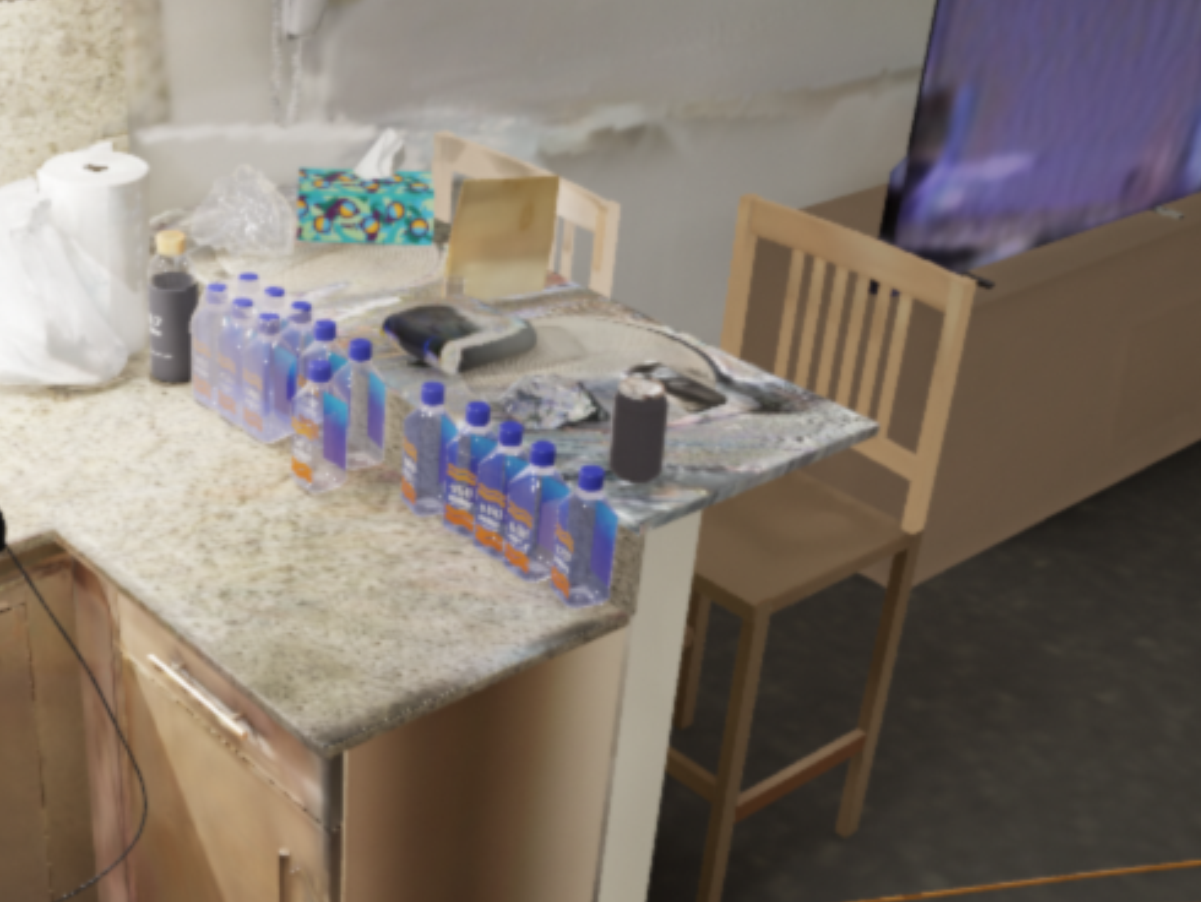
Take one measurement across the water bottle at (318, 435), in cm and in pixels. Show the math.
Physical span ~ 18.2 cm
Endpoints: (318, 358), (318, 492)
Apparent span = 492 - 358 = 134 px
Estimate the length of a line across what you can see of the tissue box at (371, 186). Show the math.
Physical span ~ 21.8 cm
Endpoints: (299, 186), (433, 186)
Apparent span = 433 - 299 = 134 px
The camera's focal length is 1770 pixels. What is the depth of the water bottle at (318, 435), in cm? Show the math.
Depth = focal length * physical span / apparent span = 1770 * 18.2 / 134 = 240.4 cm
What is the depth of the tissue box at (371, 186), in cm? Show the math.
Depth = focal length * physical span / apparent span = 1770 * 21.8 / 134 = 288.0 cm
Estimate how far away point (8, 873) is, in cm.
253.4
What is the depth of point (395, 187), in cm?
283.9
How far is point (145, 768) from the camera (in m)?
2.38
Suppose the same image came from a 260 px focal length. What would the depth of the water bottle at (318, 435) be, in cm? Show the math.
Depth = focal length * physical span / apparent span = 260 * 18.2 / 134 = 35.3 cm
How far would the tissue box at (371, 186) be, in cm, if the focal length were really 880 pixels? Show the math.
Depth = focal length * physical span / apparent span = 880 * 21.8 / 134 = 143.2 cm
